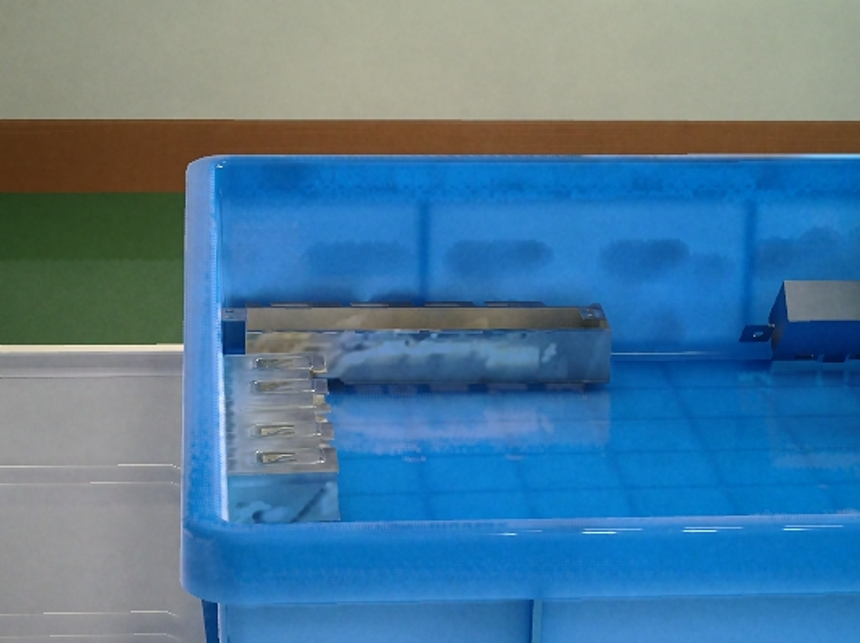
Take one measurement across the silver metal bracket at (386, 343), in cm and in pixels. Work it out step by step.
Real size ≈ 12.7 cm
Edge pixels: (245, 343), (611, 343)
Apparent size = 611 − 245 = 366 px
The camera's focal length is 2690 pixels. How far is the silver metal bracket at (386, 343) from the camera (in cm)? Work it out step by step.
Distance from the camera = focal length × real size ÷ apparent size = 2690 × 12.7 ÷ 366 = 93.3 cm
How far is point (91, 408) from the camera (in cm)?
92.7
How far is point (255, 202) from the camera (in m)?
0.947
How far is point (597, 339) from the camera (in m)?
0.939
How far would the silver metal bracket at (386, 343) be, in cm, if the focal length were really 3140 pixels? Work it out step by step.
Distance from the camera = focal length × real size ÷ apparent size = 3140 × 12.7 ÷ 366 = 109.0 cm
